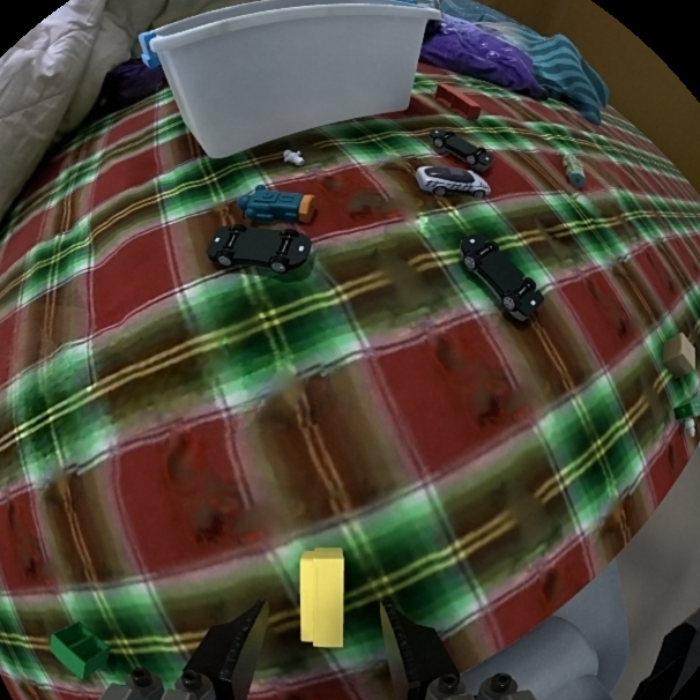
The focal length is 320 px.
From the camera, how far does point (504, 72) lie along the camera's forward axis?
0.37 metres

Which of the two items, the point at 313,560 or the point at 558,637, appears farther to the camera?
the point at 558,637

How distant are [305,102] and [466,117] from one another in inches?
7.87

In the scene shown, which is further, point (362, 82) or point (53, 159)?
point (53, 159)

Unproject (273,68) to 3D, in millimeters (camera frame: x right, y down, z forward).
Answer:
(-55, -229, 183)

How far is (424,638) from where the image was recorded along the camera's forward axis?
68mm

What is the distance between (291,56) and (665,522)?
4.672ft

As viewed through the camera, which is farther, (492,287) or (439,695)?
(492,287)

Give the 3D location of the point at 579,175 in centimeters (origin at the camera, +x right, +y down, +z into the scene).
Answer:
(25.3, -19.9, 25.5)

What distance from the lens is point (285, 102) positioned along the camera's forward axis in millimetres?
220

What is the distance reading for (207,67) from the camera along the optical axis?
0.15 m

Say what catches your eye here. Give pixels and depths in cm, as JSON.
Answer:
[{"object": "yellow toy block", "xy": [318, 616], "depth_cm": 10.1}, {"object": "black toy car", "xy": [476, 161], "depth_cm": 23.7}, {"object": "white plastic bin", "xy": [226, 67], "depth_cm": 16.3}, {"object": "purple cloth", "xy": [440, 49], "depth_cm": 36.9}, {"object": "beige cube", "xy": [676, 356], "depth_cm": 17.4}]

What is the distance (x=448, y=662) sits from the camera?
54 mm

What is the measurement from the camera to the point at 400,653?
2.38 inches

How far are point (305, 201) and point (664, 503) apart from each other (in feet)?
4.29

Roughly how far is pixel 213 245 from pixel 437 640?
22.2 cm

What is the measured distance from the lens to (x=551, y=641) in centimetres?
24.7

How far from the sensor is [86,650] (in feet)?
0.26
